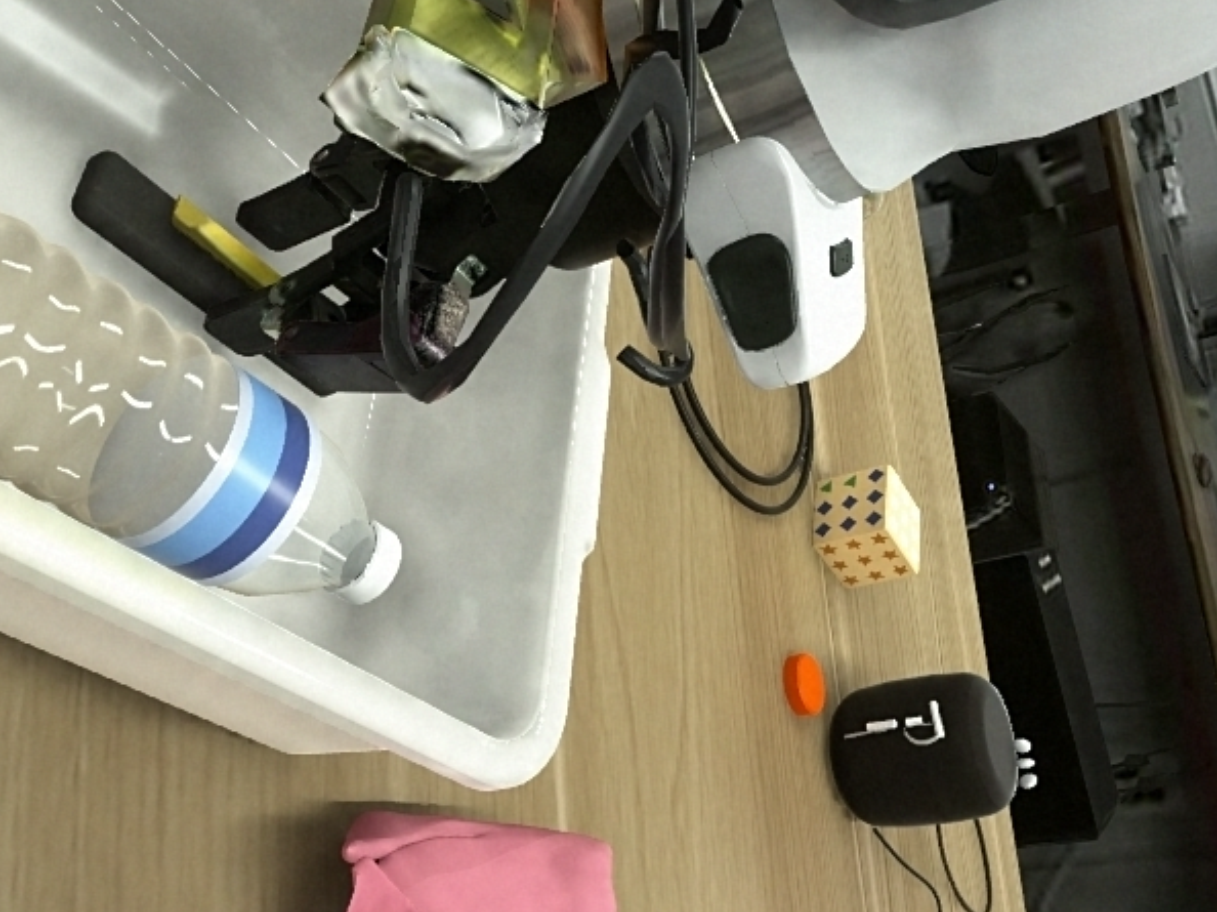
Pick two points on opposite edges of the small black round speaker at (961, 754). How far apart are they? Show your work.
Real size: about 10.3 cm
Edges: (898, 827), (1004, 705)
Size in pixels = sqrt((1004 - 898)^2 + (827 - 705)^2) = 162 px
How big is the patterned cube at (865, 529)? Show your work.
Real size: about 7.8 cm
Edges: (854, 471), (876, 581)
Size in pixels = sqrt((876 - 854)^2 + (581 - 471)^2) = 112 px
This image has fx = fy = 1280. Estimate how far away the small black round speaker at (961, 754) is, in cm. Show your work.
Depth = focal length * real size / size in pixels = 1280 * 10.3 / 162 = 81.4 cm
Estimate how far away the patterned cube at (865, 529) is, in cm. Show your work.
Depth = focal length * real size / size in pixels = 1280 * 7.8 / 112 = 89.1 cm
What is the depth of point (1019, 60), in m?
0.302
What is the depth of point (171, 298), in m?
0.433
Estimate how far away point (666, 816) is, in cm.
63.3
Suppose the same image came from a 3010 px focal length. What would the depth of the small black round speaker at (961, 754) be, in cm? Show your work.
Depth = focal length * real size / size in pixels = 3010 * 10.3 / 162 = 191.4 cm
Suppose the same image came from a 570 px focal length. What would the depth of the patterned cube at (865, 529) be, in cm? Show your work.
Depth = focal length * real size / size in pixels = 570 * 7.8 / 112 = 39.7 cm
